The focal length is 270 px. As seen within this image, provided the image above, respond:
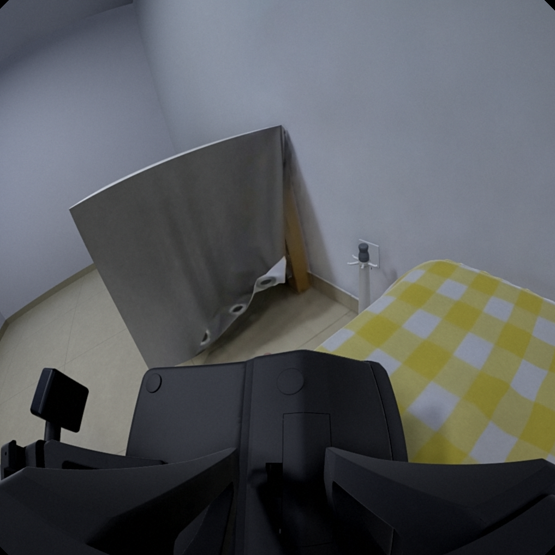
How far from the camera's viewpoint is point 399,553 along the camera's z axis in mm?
62

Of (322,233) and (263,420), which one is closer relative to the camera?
(263,420)

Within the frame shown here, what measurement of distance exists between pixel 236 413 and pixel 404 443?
0.271 feet

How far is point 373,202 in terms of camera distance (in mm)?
742

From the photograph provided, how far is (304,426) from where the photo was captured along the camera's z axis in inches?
3.59

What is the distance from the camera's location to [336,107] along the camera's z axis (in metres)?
0.65

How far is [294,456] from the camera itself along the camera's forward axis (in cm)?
8.4

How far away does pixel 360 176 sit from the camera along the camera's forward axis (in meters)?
0.73

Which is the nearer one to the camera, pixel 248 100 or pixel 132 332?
pixel 132 332

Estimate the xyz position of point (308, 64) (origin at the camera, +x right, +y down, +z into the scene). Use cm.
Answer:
(9.4, -65.2, 62.7)

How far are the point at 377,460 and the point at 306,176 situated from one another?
996 mm

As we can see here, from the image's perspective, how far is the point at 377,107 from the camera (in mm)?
545

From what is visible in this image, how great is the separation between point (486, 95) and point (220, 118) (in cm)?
131.5

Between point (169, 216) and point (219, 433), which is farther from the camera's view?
point (169, 216)

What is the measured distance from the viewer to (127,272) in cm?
79.2

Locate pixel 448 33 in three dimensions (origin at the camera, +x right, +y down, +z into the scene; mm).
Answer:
(338, -483, 284)

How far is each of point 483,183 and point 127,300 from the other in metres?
1.07
